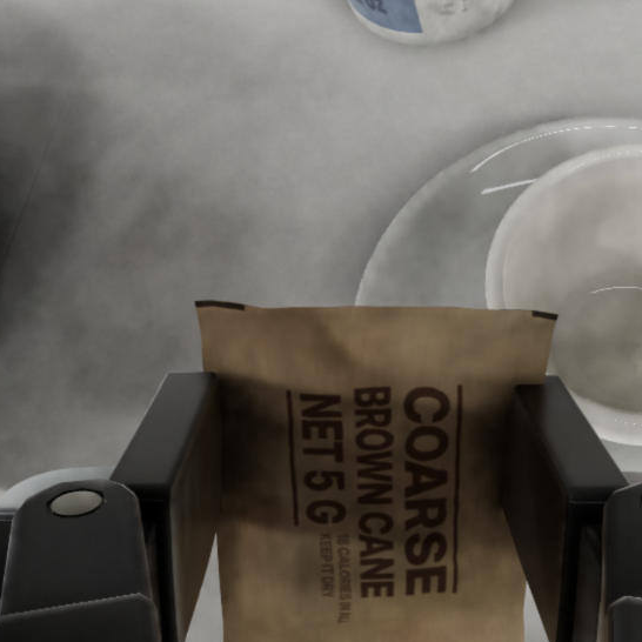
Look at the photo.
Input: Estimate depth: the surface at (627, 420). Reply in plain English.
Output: It's about 16.7 cm away.
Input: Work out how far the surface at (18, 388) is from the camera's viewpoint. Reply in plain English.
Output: Looks like 27.0 cm.
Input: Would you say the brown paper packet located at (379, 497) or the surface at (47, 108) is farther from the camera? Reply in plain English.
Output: The surface at (47, 108) is further away.
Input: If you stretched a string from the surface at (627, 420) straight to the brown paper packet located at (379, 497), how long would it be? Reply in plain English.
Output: About 6.2 cm.
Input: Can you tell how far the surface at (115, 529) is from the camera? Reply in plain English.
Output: Roughly 8.1 cm.
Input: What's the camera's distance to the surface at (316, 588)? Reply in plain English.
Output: Estimated at 13.2 cm.
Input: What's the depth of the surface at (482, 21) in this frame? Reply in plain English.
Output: It's about 27.4 cm away.
